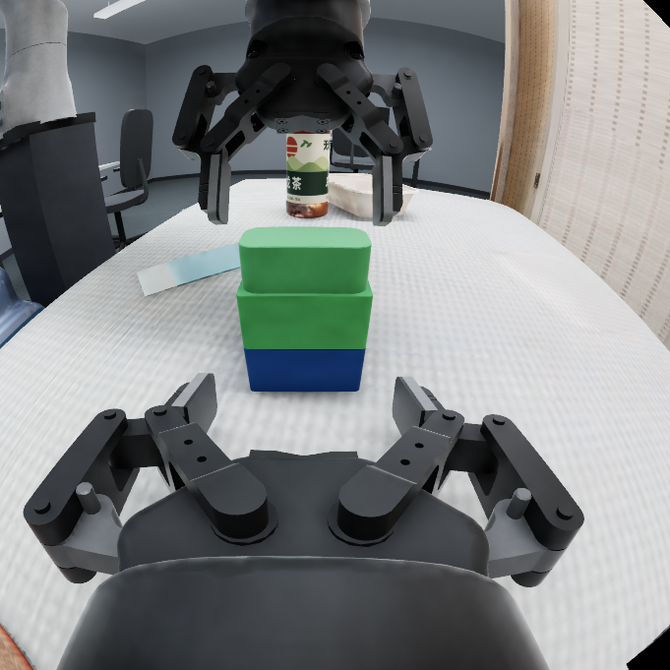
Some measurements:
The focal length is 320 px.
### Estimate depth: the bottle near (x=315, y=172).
That's 410 millimetres.

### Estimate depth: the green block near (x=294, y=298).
That's 143 millimetres.

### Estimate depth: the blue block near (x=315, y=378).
That's 175 millimetres.

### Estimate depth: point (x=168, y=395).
That's 169 millimetres.

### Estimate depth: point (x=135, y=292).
That's 264 millimetres.

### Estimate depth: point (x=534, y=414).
That's 172 millimetres.

